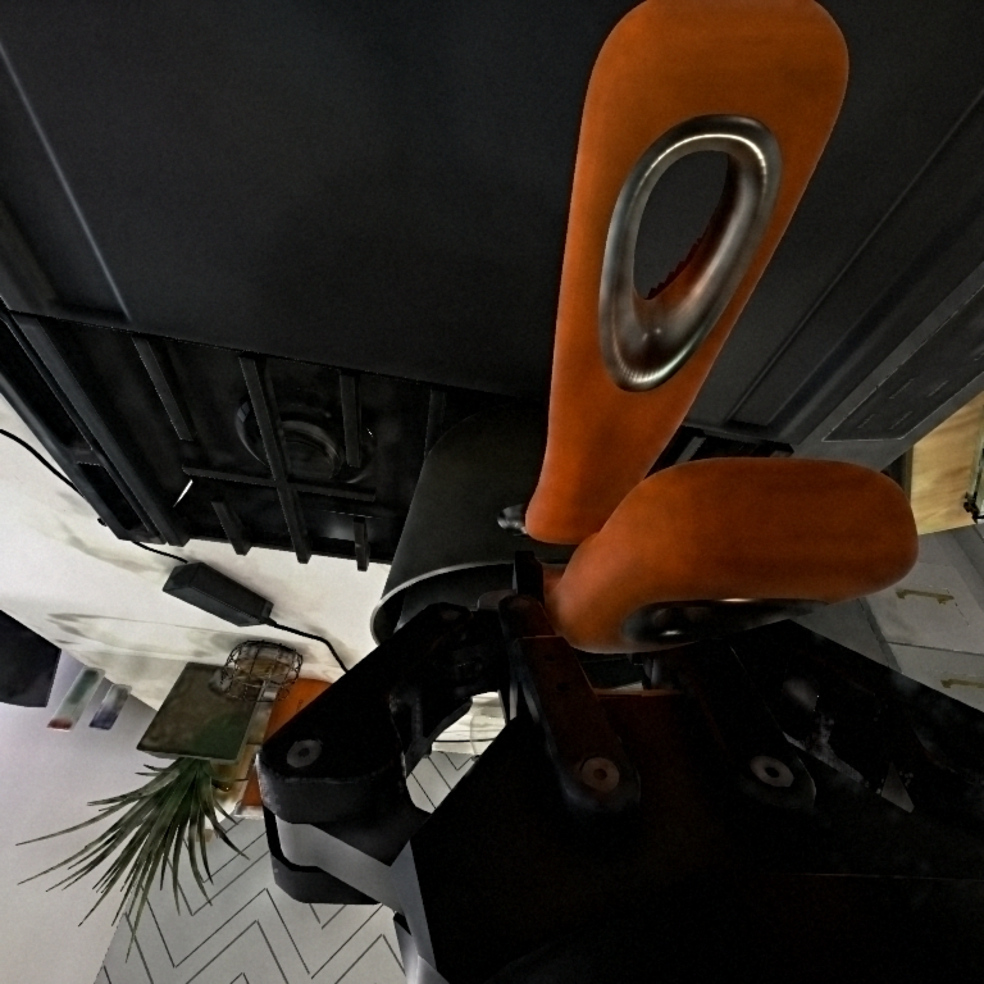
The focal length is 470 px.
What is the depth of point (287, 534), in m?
0.487
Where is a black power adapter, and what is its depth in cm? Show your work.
Location: (219, 602)
Edge pixels: (171, 571), (271, 618)
Apparent size = √((271 - 171)² + (618 - 571)²) = 110 px
True size ≈ 13.2 cm
Depth = focal length · true size / apparent size = 470 · 13.2 / 110 = 56.4 cm
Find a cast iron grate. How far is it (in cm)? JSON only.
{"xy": [91, 406], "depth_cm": 32.3}
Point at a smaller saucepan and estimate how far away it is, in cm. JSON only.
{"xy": [757, 532], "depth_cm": 4.3}
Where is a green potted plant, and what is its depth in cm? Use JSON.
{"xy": [187, 715], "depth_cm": 81.5}
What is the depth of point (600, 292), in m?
0.067
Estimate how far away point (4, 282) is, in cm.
25.3
